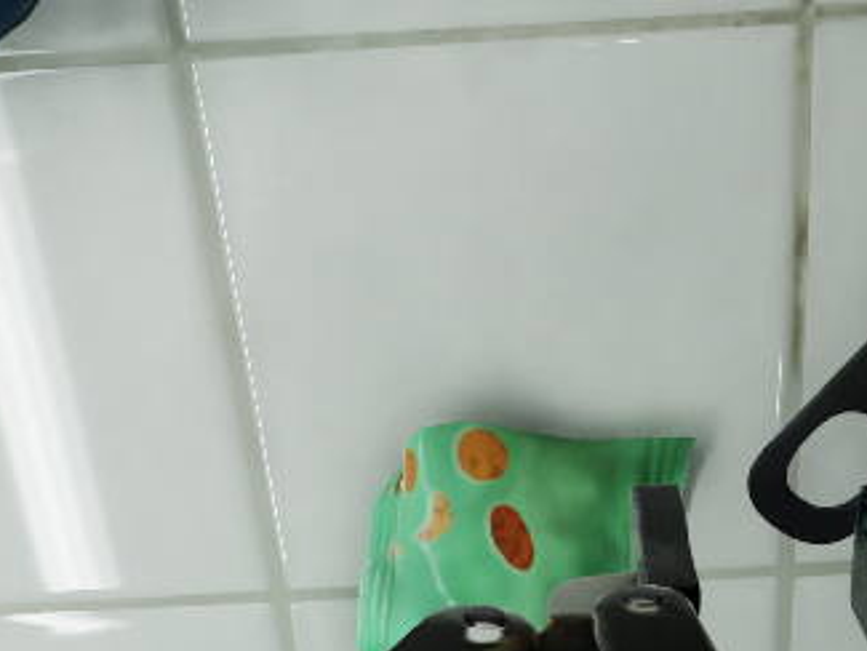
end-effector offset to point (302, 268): Left 82 mm, up 33 mm, forward 53 mm.
